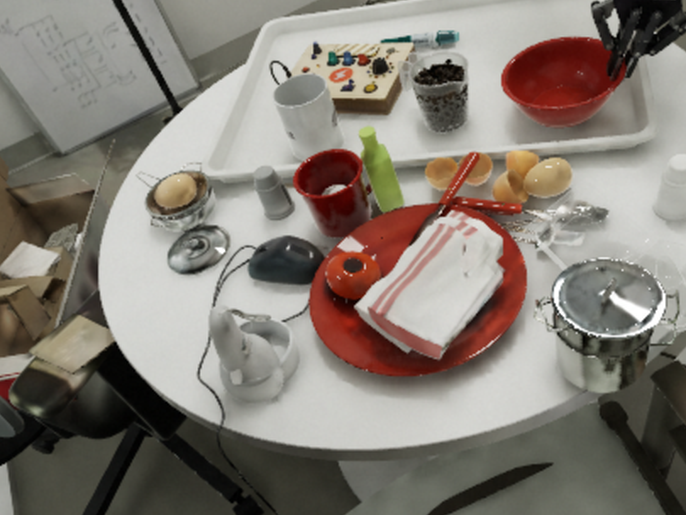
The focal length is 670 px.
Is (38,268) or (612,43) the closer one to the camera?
(612,43)

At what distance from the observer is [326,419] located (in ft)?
2.327

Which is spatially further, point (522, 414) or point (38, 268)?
point (38, 268)

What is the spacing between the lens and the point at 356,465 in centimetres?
144.8

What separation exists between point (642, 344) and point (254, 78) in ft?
2.762

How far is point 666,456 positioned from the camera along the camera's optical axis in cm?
88.5

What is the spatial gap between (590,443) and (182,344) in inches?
23.24

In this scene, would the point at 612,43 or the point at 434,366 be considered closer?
the point at 434,366

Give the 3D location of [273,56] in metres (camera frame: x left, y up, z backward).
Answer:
(0.124, 0.363, -1.260)

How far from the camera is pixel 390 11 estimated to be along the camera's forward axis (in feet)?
4.045

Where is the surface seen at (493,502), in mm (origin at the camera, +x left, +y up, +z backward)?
(-218, -354, -928)

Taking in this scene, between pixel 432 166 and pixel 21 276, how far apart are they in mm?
789

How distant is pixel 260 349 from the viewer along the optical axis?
2.402 feet

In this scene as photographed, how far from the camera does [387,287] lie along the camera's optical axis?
713 millimetres

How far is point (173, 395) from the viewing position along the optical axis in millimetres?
788

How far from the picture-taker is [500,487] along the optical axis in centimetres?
93.3

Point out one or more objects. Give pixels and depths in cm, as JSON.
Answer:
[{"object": "red striped white towel", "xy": [453, 271], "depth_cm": 70.5}, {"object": "steel pot", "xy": [605, 368], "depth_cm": 60.8}, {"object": "red bowl", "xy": [578, 66], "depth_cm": 95.5}]

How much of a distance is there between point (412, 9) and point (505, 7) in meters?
0.165
